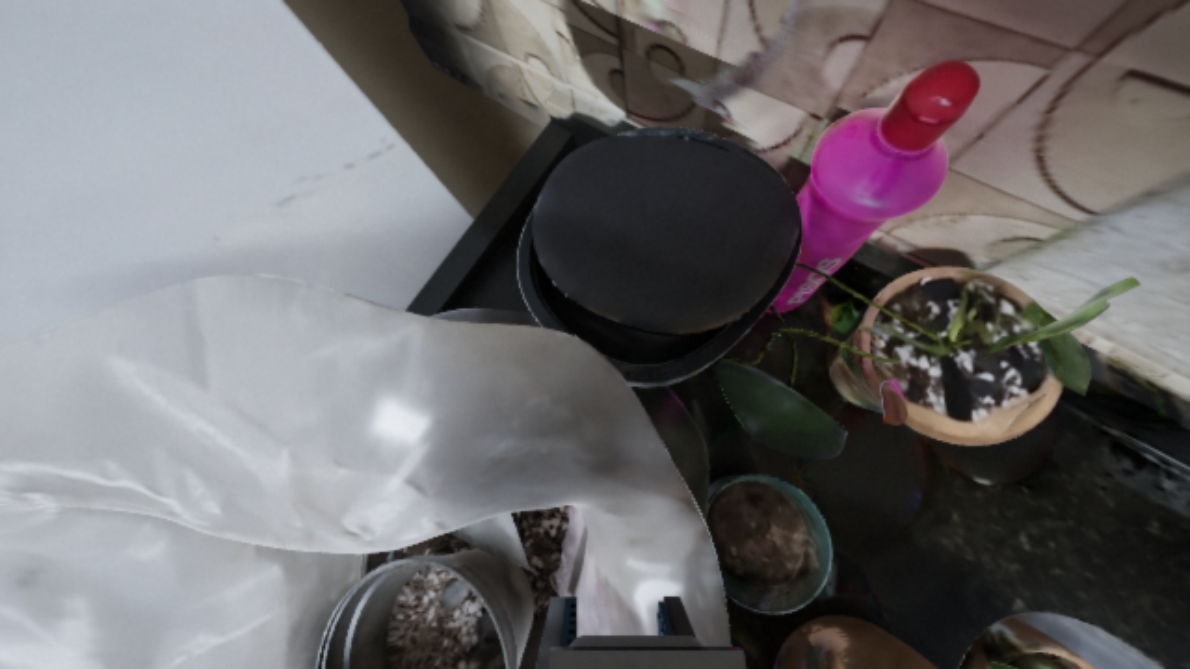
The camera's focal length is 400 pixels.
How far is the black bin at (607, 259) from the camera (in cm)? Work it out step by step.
Physical size ≈ 16.8 cm
Edges: (550, 174), (762, 315)
Size in pixels = √((762 − 550)² + (315 − 174)²) = 255 px
Depth = focal length × physical size ÷ size in pixels = 400 × 16.8 ÷ 255 = 26.4 cm
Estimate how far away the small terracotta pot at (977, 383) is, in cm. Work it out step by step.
Physical size ≈ 11.6 cm
Edges: (921, 432), (926, 267)
Size in pixels = √((926 − 921)² + (432 − 267)²) = 165 px
Depth = focal length × physical size ÷ size in pixels = 400 × 11.6 ÷ 165 = 28.1 cm
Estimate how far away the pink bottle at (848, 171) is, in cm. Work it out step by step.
Physical size ≈ 6.0 cm
Edges: (821, 135), (885, 220)
Size in pixels = √((885 − 821)² + (220 − 135)²) = 106 px
Depth = focal length × physical size ÷ size in pixels = 400 × 6.0 ÷ 106 = 22.6 cm
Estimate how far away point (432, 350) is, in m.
0.12
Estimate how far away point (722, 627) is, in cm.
19.7
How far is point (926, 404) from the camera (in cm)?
27.2
